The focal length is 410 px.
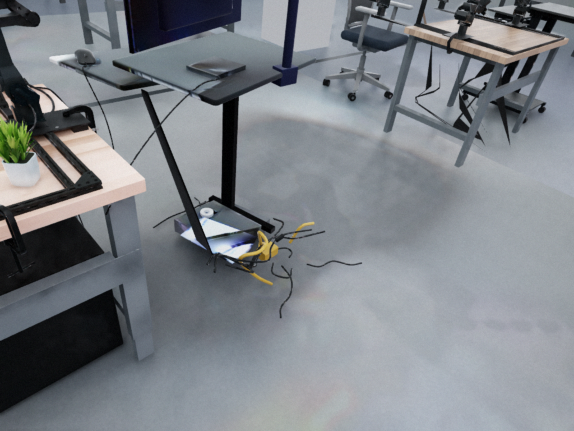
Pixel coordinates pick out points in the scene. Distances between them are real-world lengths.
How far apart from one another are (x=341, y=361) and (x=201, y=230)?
810mm

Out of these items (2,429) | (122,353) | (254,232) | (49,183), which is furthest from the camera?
(254,232)

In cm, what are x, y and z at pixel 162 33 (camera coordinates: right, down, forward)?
(-33.8, -49.4, 112.2)

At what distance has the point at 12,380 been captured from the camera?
4.335 feet

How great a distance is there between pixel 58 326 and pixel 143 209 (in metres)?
1.02

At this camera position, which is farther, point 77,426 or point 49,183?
point 77,426

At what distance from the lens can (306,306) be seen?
1863 millimetres

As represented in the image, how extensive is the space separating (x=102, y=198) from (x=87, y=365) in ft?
2.70

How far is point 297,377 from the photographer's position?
158.2cm

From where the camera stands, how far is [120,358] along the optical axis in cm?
156.0

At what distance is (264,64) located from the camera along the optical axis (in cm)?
147.7

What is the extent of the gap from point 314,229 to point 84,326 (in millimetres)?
1265

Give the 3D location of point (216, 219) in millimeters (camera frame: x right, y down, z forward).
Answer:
(-363, 22, 2124)

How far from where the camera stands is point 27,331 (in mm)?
1266

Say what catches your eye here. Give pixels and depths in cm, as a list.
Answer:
- grey square slab (221, 68): 134.4 cm
- green potted plant (21, 175): 98.1 cm
- dark grey gadget (85, 56): 149.3 cm

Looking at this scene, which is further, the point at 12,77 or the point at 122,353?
the point at 122,353

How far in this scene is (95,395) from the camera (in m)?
1.44

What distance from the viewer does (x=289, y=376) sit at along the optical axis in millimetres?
1580
